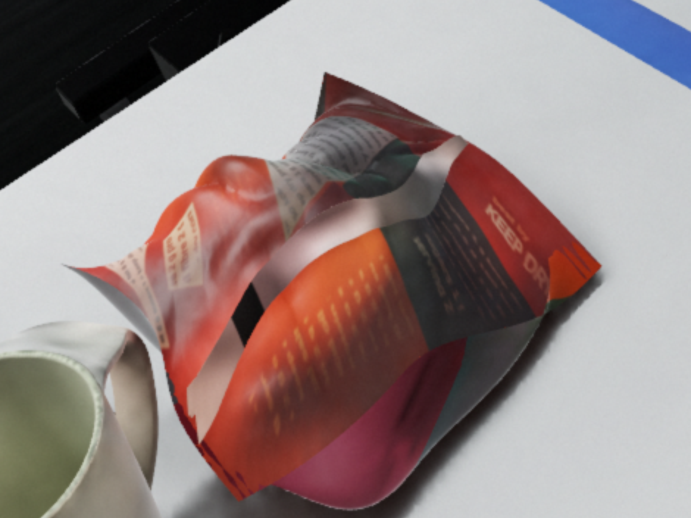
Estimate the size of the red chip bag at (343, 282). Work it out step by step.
Physical span ≈ 11.6 cm
Edge pixels: (252, 156), (451, 429)
Span in pixels = √((451 - 252)² + (429 - 156)²) = 338 px
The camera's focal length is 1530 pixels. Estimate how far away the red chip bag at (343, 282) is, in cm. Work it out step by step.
Depth = focal length × physical span / span in pixels = 1530 × 11.6 / 338 = 52.5 cm
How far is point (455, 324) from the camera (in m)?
0.520
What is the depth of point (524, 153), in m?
0.615
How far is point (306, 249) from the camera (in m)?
0.516
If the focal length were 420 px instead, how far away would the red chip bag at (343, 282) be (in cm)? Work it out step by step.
Depth = focal length × physical span / span in pixels = 420 × 11.6 / 338 = 14.4 cm
